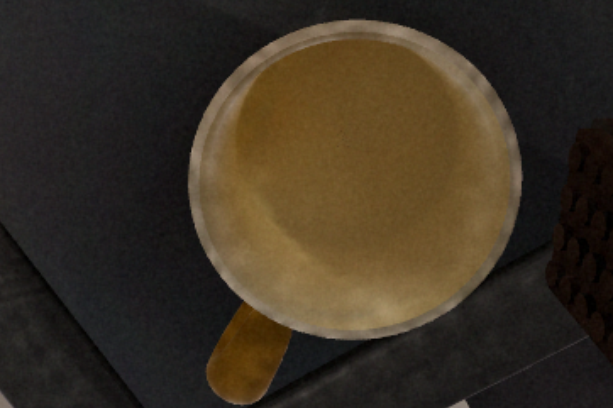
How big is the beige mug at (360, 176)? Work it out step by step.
Real size ≈ 9.2 cm
Opposite edges: (204, 248), (506, 110)
Size in the image = √((506 − 204)² + (248 − 110)²) = 332 px
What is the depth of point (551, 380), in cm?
68.0
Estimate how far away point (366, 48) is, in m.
0.26
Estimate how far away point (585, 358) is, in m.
0.67
